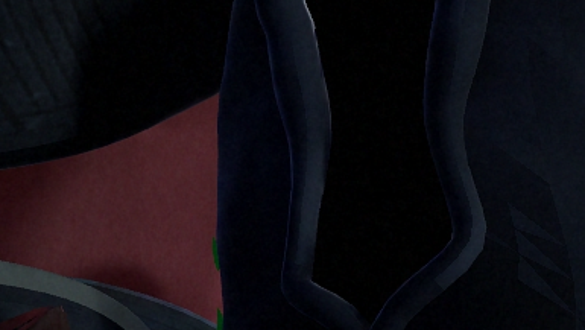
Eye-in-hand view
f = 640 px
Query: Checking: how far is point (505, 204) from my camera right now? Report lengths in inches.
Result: about 2.7 in
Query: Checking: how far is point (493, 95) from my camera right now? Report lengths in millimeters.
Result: about 78 mm
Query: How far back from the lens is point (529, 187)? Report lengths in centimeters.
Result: about 7.0 cm
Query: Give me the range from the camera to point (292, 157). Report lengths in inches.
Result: about 3.5 in
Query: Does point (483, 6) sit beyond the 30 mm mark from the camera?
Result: yes
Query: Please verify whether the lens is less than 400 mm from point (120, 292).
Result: yes
